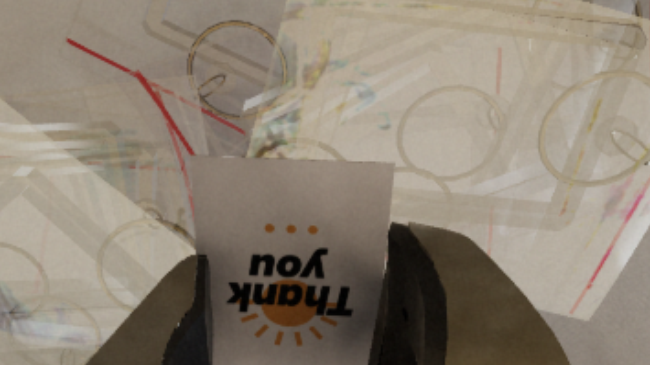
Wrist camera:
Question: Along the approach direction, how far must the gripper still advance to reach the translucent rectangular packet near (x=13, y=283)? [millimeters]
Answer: 12 mm

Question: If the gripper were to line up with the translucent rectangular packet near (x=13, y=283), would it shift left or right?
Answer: Left

